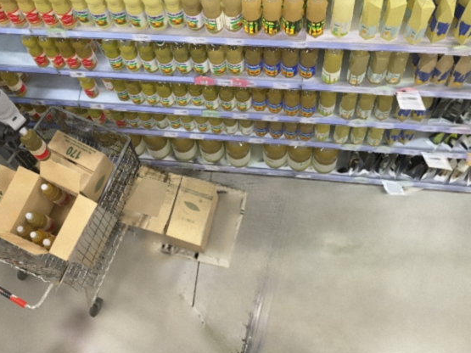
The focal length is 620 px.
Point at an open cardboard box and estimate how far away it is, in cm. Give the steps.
Position in the image: (75, 210)
Edge pixels: (25, 250), (66, 167)
Apparent size = sqrt((66 - 25)**2 + (250 - 167)**2) = 93 px
Real size ~ 43.9 cm
Distance from the camera = focal length * real size / apparent size = 620 * 43.9 / 93 = 292.7 cm
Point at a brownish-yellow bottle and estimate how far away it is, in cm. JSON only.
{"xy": [194, 6], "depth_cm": 252.4}
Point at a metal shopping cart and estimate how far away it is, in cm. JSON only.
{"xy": [96, 305], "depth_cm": 381.0}
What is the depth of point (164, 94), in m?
3.262
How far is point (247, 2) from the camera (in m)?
2.456
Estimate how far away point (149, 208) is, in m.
3.757
